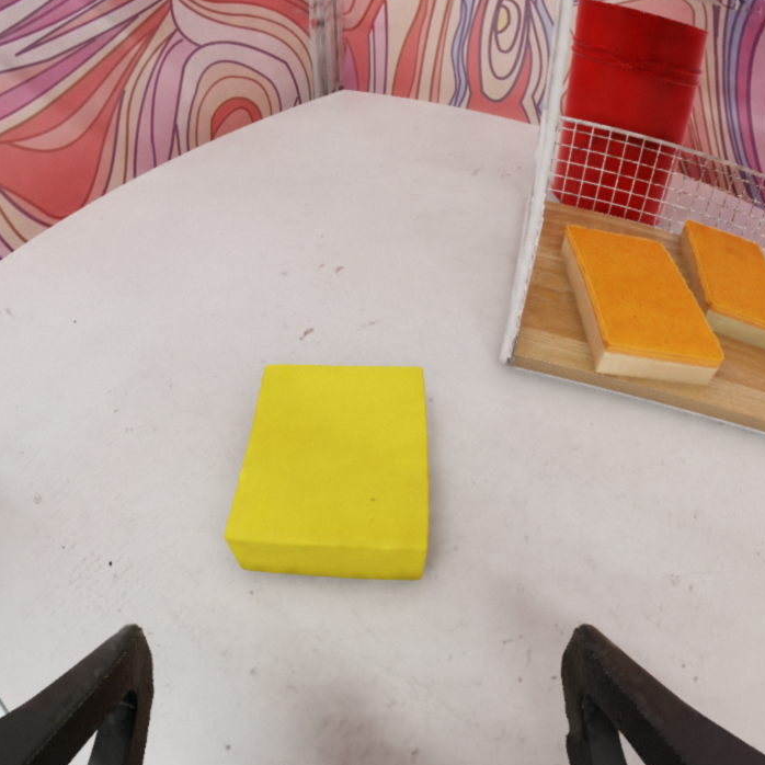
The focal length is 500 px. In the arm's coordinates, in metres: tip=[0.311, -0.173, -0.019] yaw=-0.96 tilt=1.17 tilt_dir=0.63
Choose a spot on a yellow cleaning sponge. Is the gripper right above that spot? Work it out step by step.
Yellow cleaning sponge: pixel (316, 493)
Going straight down, the gripper lands at: (366, 700)
Offset right in the picture ≈ -0.017 m
Offset up in the picture ≈ 0.065 m
Picture right, in the arm's axes = (cos(yaw), sin(yaw)) = (cos(-0.96), sin(-0.96)) = (0.574, -0.819)
Picture up, in the arm's axes = (-sin(yaw), cos(yaw)) = (0.819, 0.574)
Move = offset right × picture right + offset up × picture up = -0.017 × (0.574, -0.819) + 0.065 × (0.819, 0.574) = (0.043, 0.051) m
New position = tip + move = (0.311, -0.173) + (0.043, 0.051) = (0.354, -0.122) m
Distance to move = √(0.043² + 0.051²) = 0.067 m
Lined up (within 0.02 m)? 0.067 ≥ 0.02, so no
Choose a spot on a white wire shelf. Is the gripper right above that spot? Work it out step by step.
White wire shelf: pixel (754, 399)
Going straight down, the gripper lands at: (366, 700)
Offset right in the picture ≈ 0.206 m
Offset up in the picture ≈ 0.120 m
Picture right, in the arm's axes = (cos(yaw), sin(yaw)) = (cos(-0.96), sin(-0.96)) = (0.574, -0.819)
Picture up, in the arm's axes = (-sin(yaw), cos(yaw)) = (0.819, 0.574)
Move = offset right × picture right + offset up × picture up = 0.206 × (0.574, -0.819) + 0.120 × (0.819, 0.574) = (0.217, -0.100) m
New position = tip + move = (0.311, -0.173) + (0.217, -0.100) = (0.528, -0.273) m
Distance to move = √(0.217² + (-0.100)²) = 0.239 m
Lined up (within 0.02 m)? 0.239 ≥ 0.02, so no
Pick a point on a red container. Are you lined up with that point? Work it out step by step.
Red container: pixel (635, 50)
Going straight down, the gripper lands at: (366, 700)
Offset right in the picture ≈ 0.185 m
Offset up in the picture ≈ 0.325 m
Picture right, in the arm's axes = (cos(yaw), sin(yaw)) = (cos(-0.96), sin(-0.96)) = (0.574, -0.819)
Picture up, in the arm's axes = (-sin(yaw), cos(yaw)) = (0.819, 0.574)
Move = offset right × picture right + offset up × picture up = 0.185 × (0.574, -0.819) + 0.325 × (0.819, 0.574) = (0.372, 0.035) m
New position = tip + move = (0.311, -0.173) + (0.372, 0.035) = (0.683, -0.138) m
Distance to move = √(0.372² + 0.035²) = 0.374 m
Lined up (within 0.02 m)? 0.374 ≥ 0.02, so no
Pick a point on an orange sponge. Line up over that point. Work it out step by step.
Orange sponge: pixel (733, 286)
Going straight down, the gripper lands at: (366, 700)
Offset right in the picture ≈ 0.226 m
Offset up in the picture ≈ 0.196 m
Picture right, in the arm's axes = (cos(yaw), sin(yaw)) = (cos(-0.96), sin(-0.96)) = (0.574, -0.819)
Picture up, in the arm's axes = (-sin(yaw), cos(yaw)) = (0.819, 0.574)
Move = offset right × picture right + offset up × picture up = 0.226 × (0.574, -0.819) + 0.196 × (0.819, 0.574) = (0.290, -0.073) m
New position = tip + move = (0.311, -0.173) + (0.290, -0.073) = (0.601, -0.246) m
Distance to move = √(0.290² + (-0.073)²) = 0.299 m
Already lined up (within 0.02 m)? 0.299 ≥ 0.02, so no
